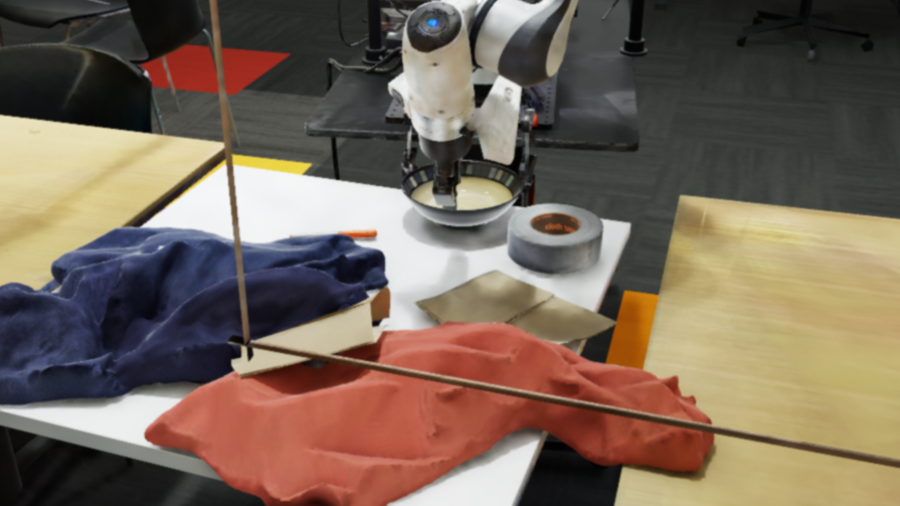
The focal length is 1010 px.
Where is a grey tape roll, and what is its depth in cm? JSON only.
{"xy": [570, 246], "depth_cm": 149.9}
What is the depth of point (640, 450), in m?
1.130
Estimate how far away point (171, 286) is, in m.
1.345
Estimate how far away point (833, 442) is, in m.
1.172
